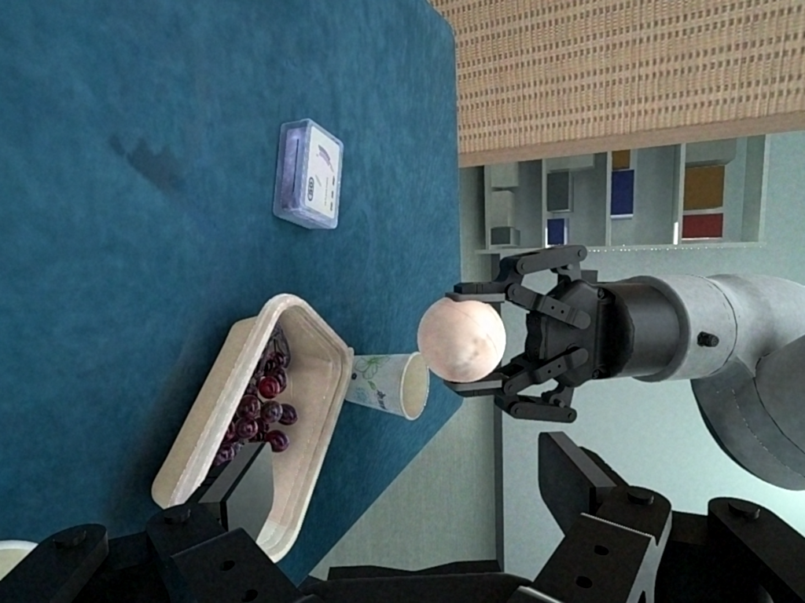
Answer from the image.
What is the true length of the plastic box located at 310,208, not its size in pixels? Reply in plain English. around 9.4 centimeters
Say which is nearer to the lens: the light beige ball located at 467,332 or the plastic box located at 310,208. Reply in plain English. The light beige ball is in front.
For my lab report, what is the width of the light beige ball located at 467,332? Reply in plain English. 6.0 centimeters
